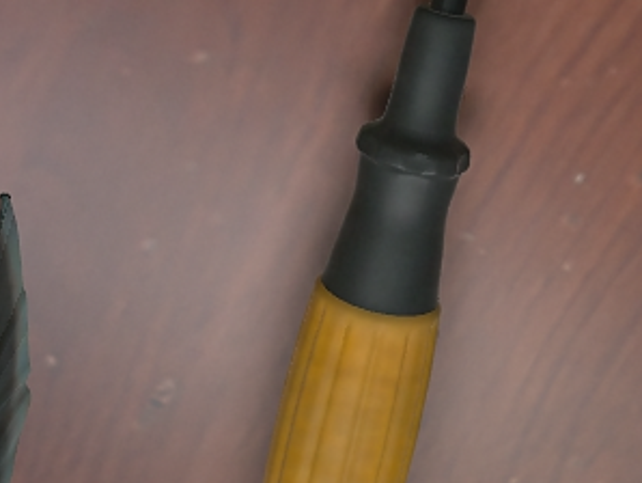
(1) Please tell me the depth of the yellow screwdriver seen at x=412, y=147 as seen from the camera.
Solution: 17.9 centimeters
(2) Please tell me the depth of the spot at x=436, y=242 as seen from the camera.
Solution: 18.6 centimeters
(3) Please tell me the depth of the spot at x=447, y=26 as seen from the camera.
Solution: 17.5 centimeters
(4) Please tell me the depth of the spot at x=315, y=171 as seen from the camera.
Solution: 19.7 centimeters
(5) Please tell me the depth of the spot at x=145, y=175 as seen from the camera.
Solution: 19.7 centimeters
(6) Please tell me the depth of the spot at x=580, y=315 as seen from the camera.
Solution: 20.7 centimeters
